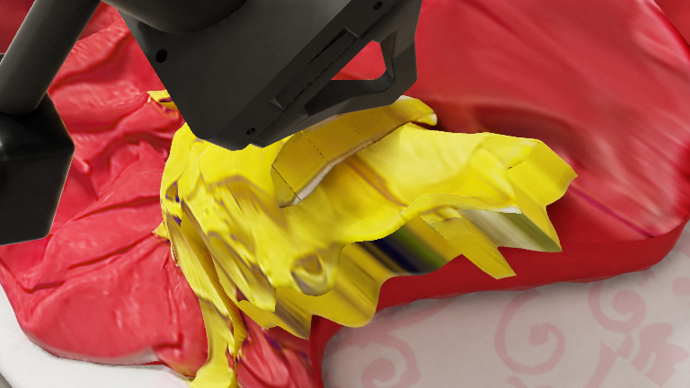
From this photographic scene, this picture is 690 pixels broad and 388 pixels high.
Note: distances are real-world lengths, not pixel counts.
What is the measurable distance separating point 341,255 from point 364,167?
0.121ft

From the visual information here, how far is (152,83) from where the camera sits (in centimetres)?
46.0

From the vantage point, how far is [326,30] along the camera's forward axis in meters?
0.202

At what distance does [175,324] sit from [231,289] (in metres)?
0.052

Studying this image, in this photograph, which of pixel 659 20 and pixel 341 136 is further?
pixel 659 20

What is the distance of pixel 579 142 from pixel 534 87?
3.2 cm

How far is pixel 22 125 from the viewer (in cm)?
23.0

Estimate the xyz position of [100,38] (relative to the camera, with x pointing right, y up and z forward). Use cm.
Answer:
(-13.3, 8.5, 46.2)

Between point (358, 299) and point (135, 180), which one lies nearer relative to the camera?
point (358, 299)

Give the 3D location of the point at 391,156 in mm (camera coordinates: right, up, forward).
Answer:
(19, 15, 350)

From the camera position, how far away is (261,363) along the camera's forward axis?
1.315 feet

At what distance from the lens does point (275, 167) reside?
0.347 metres

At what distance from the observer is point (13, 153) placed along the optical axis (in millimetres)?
224

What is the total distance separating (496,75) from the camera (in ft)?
1.234

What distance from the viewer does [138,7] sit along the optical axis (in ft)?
0.678

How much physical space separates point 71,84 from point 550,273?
271 mm

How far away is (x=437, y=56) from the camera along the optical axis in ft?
1.231

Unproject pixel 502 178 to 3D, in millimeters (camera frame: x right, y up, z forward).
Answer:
(63, 6, 343)

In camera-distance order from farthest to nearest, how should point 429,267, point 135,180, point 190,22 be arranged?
point 135,180, point 429,267, point 190,22

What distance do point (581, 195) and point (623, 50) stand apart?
0.242 ft

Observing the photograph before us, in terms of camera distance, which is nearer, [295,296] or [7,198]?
[7,198]

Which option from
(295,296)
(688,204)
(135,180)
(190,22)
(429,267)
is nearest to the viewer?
(190,22)

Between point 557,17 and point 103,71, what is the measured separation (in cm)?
24.0
